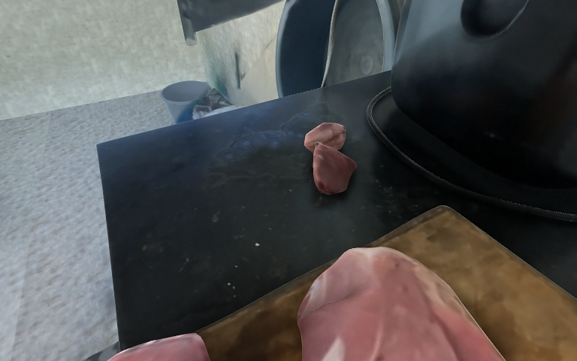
If I'm looking through this camera, how far away is the long thin cable at (x=330, y=53)? No need to be exact.

43 centimeters

Tell me the distance from the viewpoint to pixel (x=433, y=73). No need to be exact.

33 centimeters

does pixel (x=276, y=4) exceed 200 centimeters in distance from the camera

no

Based on this photo, what's the distance between pixel (x=344, y=65) and the long thin cable at (x=330, y=53)? No need to be exact.

47 centimeters

Has pixel (x=296, y=314) got more than 13 centimeters of space between it and the camera?

yes

